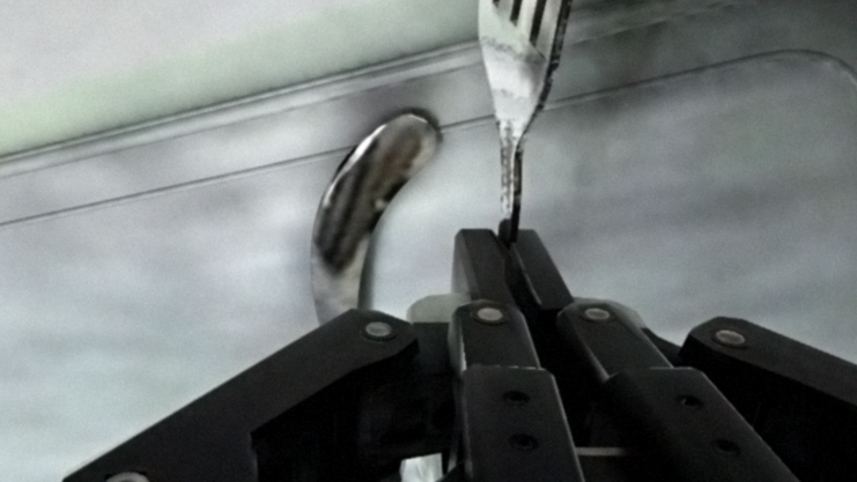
- Along the direction of approach, how far does the spoon located at (342, 265) lie ahead of the tips?
A) 5.4 centimeters B) 8.5 centimeters
- A
- Give the horizontal offset in the image from the fingertips to the spoon located at (342, 265).
A) 3.1 centimeters left B) 3.1 centimeters right
- A
